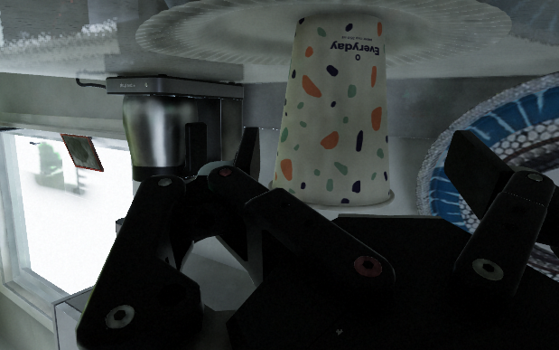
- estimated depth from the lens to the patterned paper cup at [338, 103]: 199 millimeters
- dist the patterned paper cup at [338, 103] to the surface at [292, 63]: 44 millimeters
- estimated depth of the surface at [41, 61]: 470 millimeters
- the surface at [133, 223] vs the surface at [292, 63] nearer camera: the surface at [133, 223]
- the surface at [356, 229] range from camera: 93 millimeters
